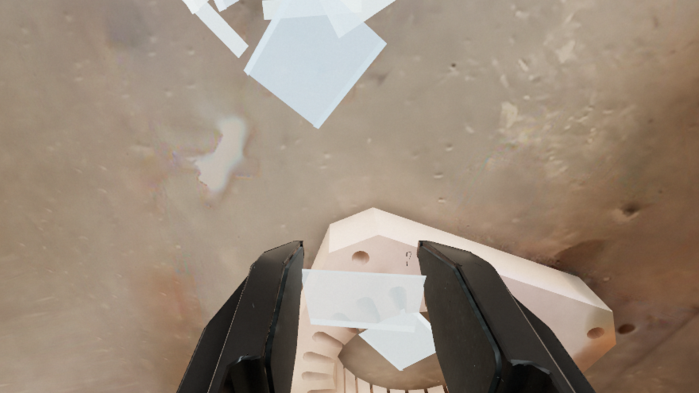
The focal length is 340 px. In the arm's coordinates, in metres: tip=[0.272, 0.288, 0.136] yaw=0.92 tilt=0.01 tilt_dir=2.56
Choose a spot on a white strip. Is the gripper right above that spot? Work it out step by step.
White strip: pixel (216, 28)
Where the gripper would land: (354, 193)
Error right in the image ≈ -0.046 m
Error up in the image ≈ 0.060 m
Image right, in the arm's axes = (cos(yaw), sin(yaw)) = (cos(0.92), sin(0.92)) = (0.606, 0.796)
Image up, in the arm's axes = (-sin(yaw), cos(yaw)) = (-0.796, 0.606)
Move = error right * image right + error up * image up = -0.046 * (0.606, 0.796) + 0.060 * (-0.796, 0.606) = (-0.076, 0.000) m
Goal = tip + move = (0.272, 0.288) + (-0.076, 0.000) = (0.196, 0.288) m
Length of the move = sqrt((-0.076)^2 + 0.000^2) = 0.076 m
Lined up (within 0.02 m)? 0.076 >= 0.02, so no
